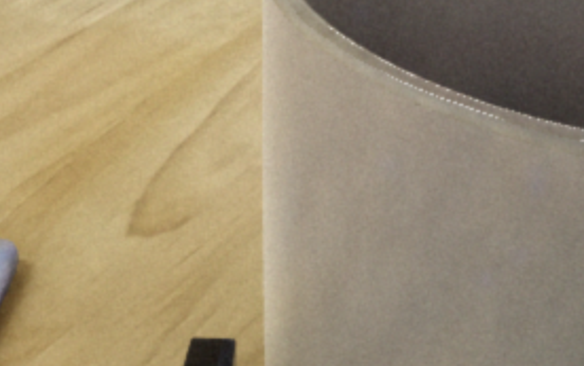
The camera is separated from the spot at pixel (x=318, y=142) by 4.2 inches.
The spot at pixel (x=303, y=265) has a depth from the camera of 4.7 inches.
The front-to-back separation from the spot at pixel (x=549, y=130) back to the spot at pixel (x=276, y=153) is 1.2 inches.
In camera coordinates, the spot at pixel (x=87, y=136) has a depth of 12.6 inches.
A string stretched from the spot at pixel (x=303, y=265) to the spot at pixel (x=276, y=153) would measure 0.5 inches.
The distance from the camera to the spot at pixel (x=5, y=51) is 14.3 inches.
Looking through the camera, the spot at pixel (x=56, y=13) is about 15.5 inches away.
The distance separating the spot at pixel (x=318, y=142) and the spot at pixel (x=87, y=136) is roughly 8.8 inches.
